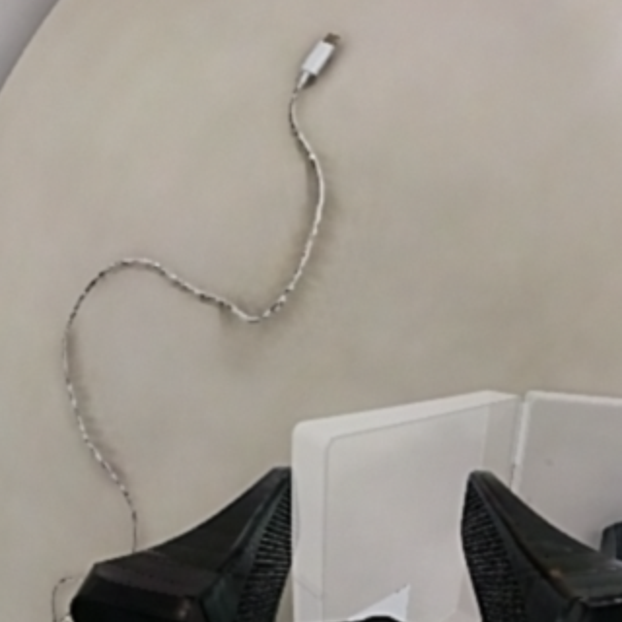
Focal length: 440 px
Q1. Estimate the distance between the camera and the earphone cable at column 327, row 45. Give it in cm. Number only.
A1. 18.0

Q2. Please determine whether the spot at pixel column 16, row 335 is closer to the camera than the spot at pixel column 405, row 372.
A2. No

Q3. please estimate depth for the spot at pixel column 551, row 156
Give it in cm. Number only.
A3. 15.6

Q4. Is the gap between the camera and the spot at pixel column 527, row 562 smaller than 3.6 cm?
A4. No

